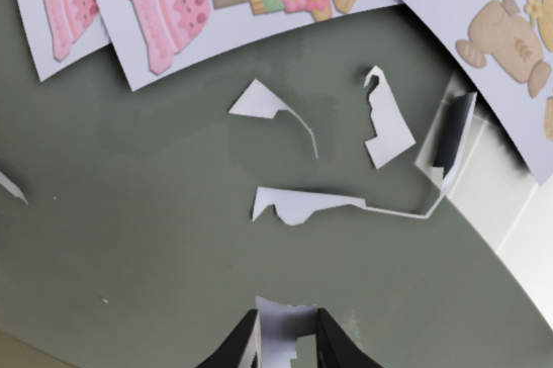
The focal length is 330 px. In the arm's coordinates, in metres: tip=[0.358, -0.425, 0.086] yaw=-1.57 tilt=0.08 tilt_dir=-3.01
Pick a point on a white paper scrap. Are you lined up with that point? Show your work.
White paper scrap: pixel (287, 201)
Where the gripper would land: (285, 227)
Error right in the picture ≈ 0.002 m
Error up in the picture ≈ 0.016 m
Picture right, in the arm's axes = (cos(yaw), sin(yaw)) = (cos(-1.57), sin(-1.57)) = (0.001, -1.000)
Picture up, in the arm's axes = (-sin(yaw), cos(yaw)) = (1.000, 0.001)
Move = error right × picture right + error up × picture up = 0.002 × (0.001, -1.000) + 0.016 × (1.000, 0.001) = (0.016, -0.002) m
Goal = tip + move = (0.358, -0.425) + (0.016, -0.002) = (0.374, -0.427) m
Distance to move = √(0.016² + (-0.002)²) = 0.016 m
Lined up (within 0.02 m)? 0.016 < 0.02, so yes
